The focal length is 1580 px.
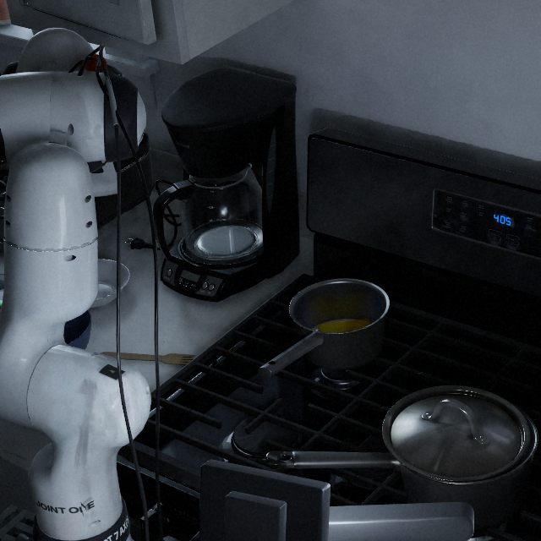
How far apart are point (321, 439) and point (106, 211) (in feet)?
2.517

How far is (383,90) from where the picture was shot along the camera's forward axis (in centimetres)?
261.7

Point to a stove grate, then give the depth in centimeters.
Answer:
[495,338], 246.8 centimeters

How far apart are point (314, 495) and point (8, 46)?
197.4 centimetres

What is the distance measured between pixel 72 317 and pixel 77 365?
0.057 m

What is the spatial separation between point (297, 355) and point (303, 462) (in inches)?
11.11

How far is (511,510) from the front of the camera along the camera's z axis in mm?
2079

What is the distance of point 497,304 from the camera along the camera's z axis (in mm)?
2491

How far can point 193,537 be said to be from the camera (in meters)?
2.252

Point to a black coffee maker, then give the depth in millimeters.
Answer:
(244, 123), 2596 millimeters

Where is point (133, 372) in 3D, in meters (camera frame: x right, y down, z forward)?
(-0.162, 0.120, 1.861)

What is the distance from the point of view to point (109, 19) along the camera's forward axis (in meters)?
2.431

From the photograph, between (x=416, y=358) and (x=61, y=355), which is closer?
(x=61, y=355)

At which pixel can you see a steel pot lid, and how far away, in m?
(416, 434), 2.095 m

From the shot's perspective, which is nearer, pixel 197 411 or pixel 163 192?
pixel 197 411

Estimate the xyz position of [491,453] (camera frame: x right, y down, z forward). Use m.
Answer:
(0.289, 0.239, 2.063)

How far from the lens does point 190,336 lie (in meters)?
2.619

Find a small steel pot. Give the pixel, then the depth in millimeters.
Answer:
(370, 343), 2417 millimeters

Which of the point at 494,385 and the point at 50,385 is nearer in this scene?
the point at 50,385

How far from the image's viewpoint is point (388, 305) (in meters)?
2.430

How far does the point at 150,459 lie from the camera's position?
2.296 metres
